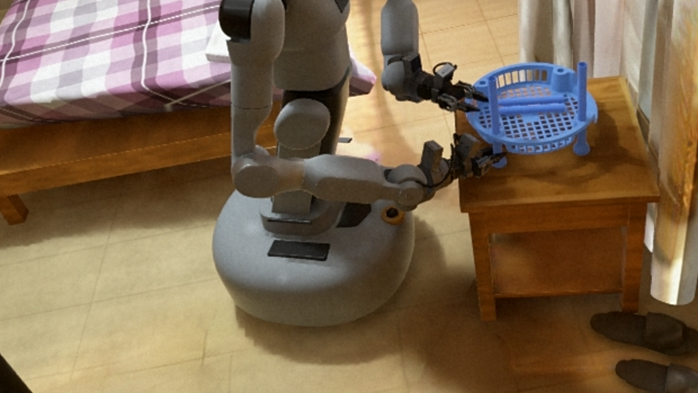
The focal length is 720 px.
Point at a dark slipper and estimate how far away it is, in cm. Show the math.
Location: (617, 324)
Edge pixels: (643, 346), (652, 311)
Apparent span = √((652 - 643)² + (346 - 311)²) = 36 px
Real span ≈ 9.7 cm
Distance = focal length · real span / apparent span = 720 · 9.7 / 36 = 194.0 cm
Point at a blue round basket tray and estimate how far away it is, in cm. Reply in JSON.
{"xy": [555, 74], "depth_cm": 194.1}
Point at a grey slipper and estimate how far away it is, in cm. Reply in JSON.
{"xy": [662, 381], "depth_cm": 180.5}
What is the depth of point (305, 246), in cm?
204.3
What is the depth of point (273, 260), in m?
2.03
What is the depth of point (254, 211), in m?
2.19
